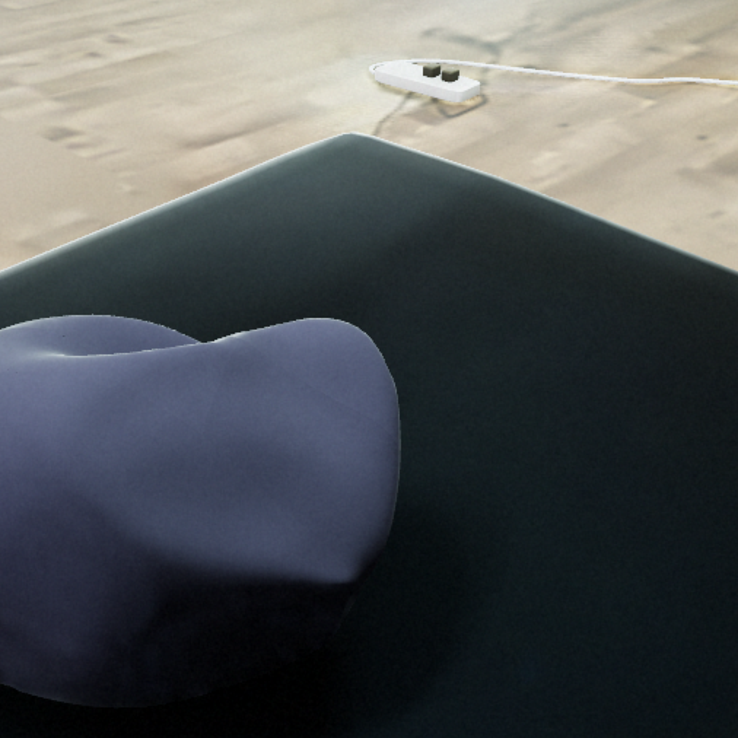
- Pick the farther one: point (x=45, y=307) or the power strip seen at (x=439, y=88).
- The power strip seen at (x=439, y=88)
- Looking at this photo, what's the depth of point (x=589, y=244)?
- Approx. 44.8 cm
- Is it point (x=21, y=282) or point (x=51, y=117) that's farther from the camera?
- Point (x=51, y=117)
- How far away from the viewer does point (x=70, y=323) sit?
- Approx. 27.9 cm
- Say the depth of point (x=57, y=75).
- Approx. 210.2 cm
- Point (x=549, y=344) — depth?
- Approx. 40.0 cm
